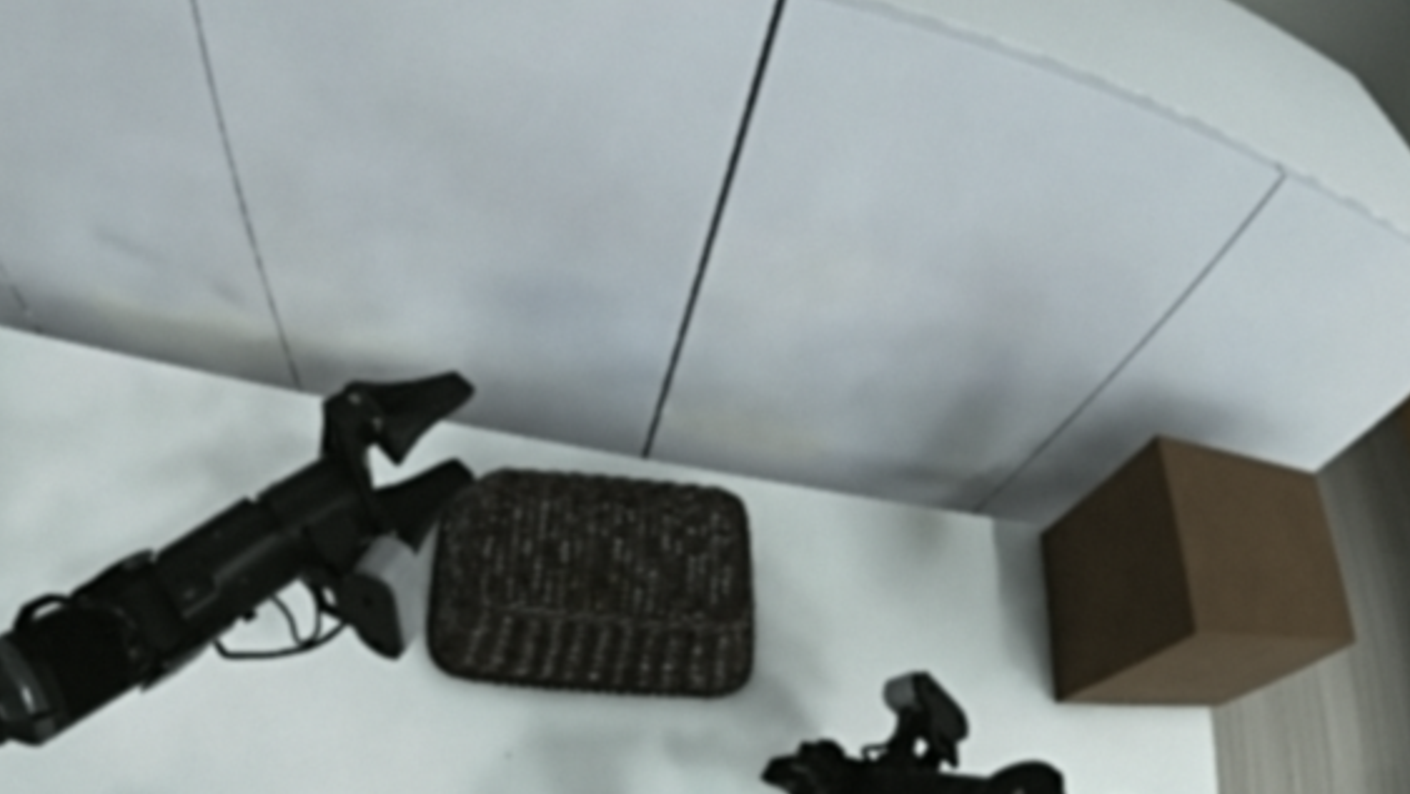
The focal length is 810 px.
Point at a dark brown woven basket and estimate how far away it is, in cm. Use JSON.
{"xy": [674, 667], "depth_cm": 65.1}
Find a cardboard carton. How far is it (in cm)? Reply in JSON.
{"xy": [1185, 549], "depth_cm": 58.0}
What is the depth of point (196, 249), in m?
0.736
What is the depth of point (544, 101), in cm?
55.7
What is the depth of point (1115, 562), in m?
0.673
